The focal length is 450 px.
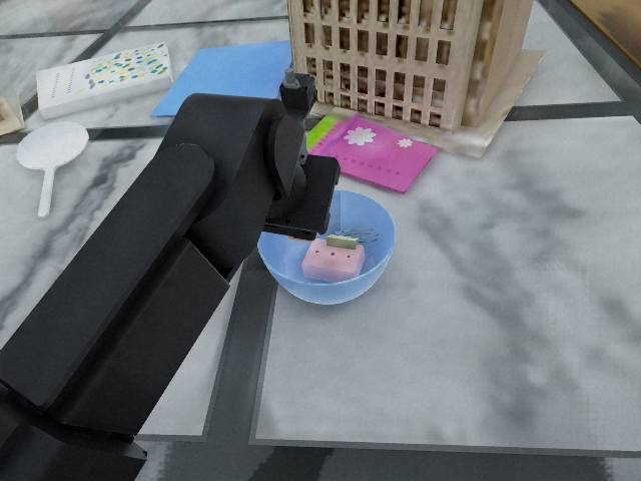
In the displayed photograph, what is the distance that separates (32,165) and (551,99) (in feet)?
2.900

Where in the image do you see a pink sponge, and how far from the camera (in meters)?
(338, 263), 0.500 meters

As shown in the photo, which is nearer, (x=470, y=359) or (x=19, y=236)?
(x=470, y=359)

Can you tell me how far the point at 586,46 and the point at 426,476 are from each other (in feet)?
3.047

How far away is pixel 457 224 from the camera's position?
572 millimetres

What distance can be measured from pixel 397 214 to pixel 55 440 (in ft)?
1.557

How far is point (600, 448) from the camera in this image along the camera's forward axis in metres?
0.368

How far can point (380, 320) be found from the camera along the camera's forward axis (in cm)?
47.7

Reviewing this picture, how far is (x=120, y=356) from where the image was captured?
21.4 centimetres

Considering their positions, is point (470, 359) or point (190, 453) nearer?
point (190, 453)

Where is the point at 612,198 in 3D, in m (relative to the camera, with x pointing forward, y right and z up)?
(0.582, 0.380, 0.054)

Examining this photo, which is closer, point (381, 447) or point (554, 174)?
point (381, 447)

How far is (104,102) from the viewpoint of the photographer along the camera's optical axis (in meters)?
0.908

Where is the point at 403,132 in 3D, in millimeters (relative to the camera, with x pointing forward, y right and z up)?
(727, 134, 175)

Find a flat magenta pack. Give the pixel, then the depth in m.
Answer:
(372, 141), 0.708 m

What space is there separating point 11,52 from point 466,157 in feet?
4.012

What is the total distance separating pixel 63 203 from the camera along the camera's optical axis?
2.225 ft

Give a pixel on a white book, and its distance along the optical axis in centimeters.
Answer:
(84, 80), 95.2 centimeters

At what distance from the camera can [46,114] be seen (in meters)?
0.879

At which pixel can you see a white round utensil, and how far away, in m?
[48, 149], 0.779 m

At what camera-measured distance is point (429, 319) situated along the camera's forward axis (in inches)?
18.62
